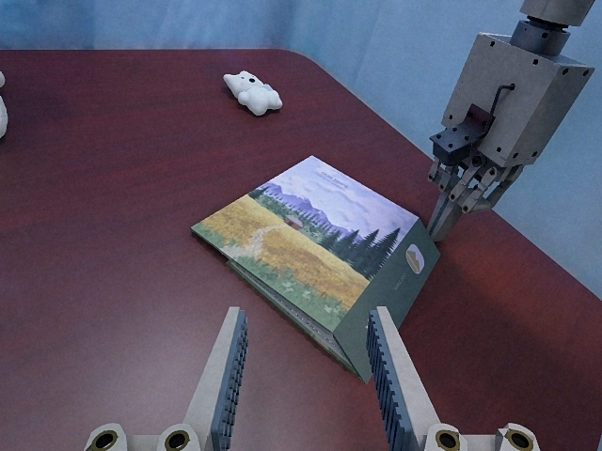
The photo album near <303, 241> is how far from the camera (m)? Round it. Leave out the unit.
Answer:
0.32
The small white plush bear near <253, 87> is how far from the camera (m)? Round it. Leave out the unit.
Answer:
0.46
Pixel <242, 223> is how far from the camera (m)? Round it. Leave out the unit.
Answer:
0.32
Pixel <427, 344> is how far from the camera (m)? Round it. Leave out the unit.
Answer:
0.31
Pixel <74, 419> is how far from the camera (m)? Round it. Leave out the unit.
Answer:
0.20
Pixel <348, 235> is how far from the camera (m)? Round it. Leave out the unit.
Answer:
0.35
